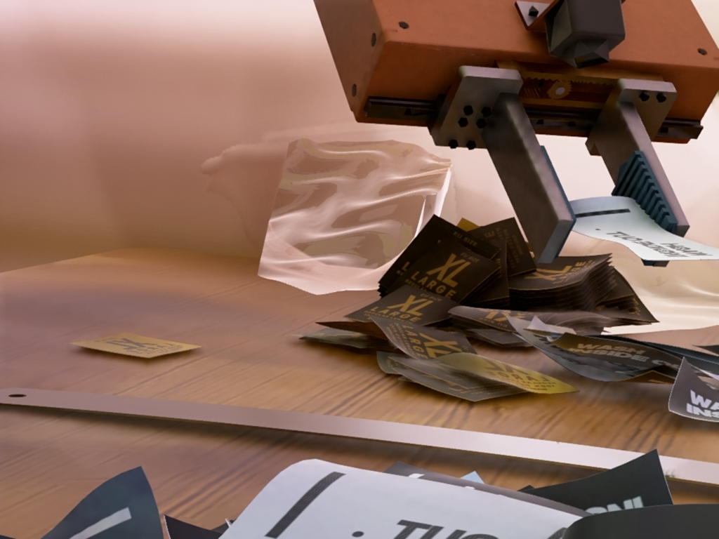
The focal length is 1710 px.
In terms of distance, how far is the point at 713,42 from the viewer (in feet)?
2.399

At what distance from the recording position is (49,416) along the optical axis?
544 mm

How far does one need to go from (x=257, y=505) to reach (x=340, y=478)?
0.018 meters

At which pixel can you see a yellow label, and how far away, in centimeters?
(158, 348), 67.0 centimeters

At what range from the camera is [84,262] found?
3.058 ft

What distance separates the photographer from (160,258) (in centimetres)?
96.8

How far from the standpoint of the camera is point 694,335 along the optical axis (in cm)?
80.2

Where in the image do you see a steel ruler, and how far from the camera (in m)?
(164, 412), 0.541 m

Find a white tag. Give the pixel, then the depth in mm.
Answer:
(626, 220), 661 mm

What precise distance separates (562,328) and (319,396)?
0.142 meters

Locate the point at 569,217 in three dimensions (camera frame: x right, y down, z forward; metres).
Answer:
(0.078, -0.019, 0.636)

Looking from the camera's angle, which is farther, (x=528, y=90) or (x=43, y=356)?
(x=528, y=90)

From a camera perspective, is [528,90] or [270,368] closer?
[270,368]

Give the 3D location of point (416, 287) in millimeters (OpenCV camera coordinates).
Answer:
(27, 8, 801)

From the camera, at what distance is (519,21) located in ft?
2.293

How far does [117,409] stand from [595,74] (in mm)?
262

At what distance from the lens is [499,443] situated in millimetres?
519

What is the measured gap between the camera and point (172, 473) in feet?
1.578

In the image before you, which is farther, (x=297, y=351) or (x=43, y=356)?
(x=297, y=351)

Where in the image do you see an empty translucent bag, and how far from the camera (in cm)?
[329,223], 93.4 cm

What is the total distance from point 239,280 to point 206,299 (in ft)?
0.253
